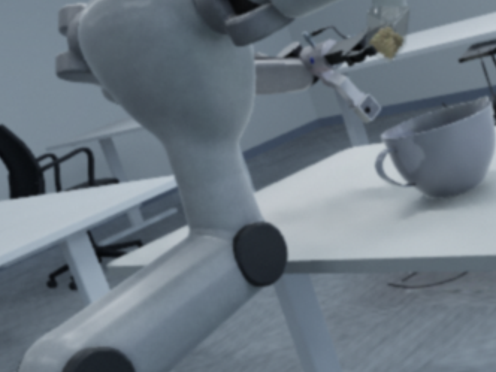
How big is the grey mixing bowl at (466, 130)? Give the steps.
Physical size ~ 21.8 cm
Edges: (376, 173), (495, 138)
Apparent size = sqrt((495 - 376)**2 + (173 - 138)**2) = 124 px
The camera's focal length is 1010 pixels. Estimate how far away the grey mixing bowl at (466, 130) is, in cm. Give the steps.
Distance = focal length * physical size / apparent size = 1010 * 21.8 / 124 = 177.6 cm
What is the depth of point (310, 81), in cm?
200.7
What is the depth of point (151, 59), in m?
1.462
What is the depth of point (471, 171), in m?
1.768
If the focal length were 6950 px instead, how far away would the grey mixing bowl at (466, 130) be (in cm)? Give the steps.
Distance = focal length * physical size / apparent size = 6950 * 21.8 / 124 = 1221.9 cm
